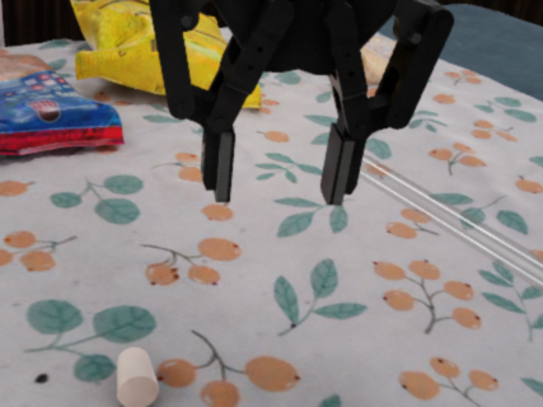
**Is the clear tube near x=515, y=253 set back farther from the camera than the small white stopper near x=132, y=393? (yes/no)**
yes

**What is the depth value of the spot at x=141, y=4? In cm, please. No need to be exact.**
77

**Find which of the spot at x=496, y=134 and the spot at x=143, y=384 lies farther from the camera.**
spot at x=496, y=134

